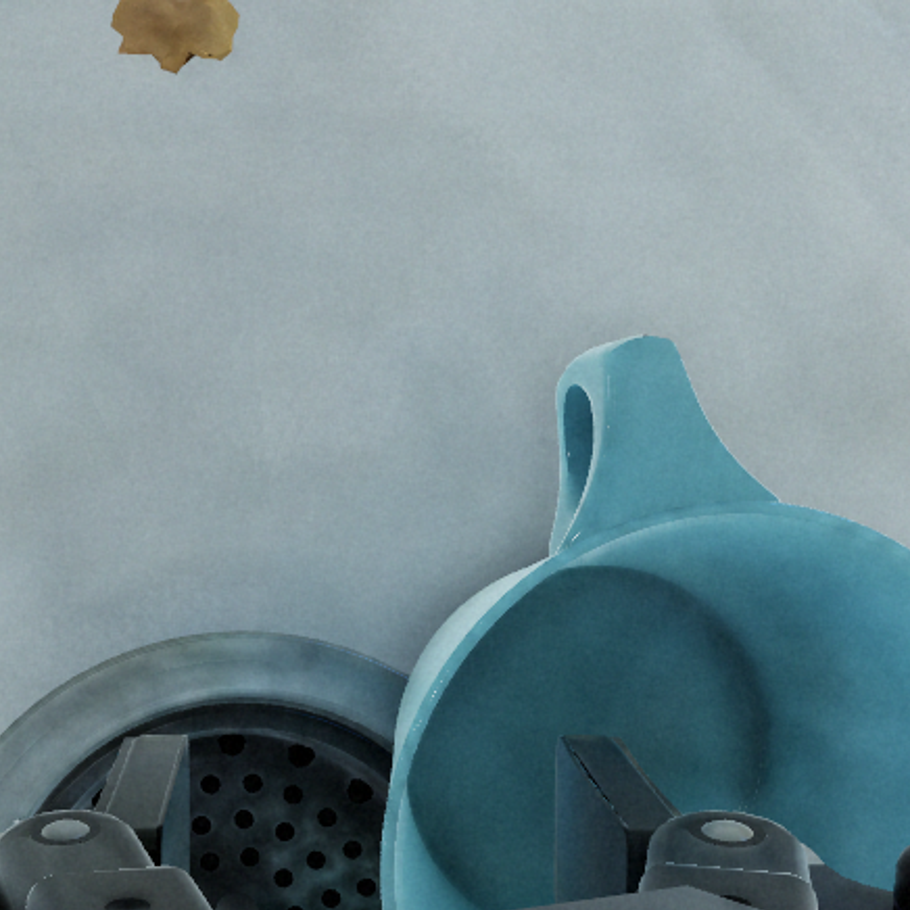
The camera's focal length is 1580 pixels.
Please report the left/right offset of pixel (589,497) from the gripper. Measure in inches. 1.2 to the right
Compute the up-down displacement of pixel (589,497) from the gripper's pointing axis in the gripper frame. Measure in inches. 1.3 up
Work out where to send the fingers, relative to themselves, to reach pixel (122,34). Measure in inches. 1.4 to the left, 4.1 up, 3.2 forward
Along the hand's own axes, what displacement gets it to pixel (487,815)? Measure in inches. 1.0 to the right, 1.1 down, 3.4 forward
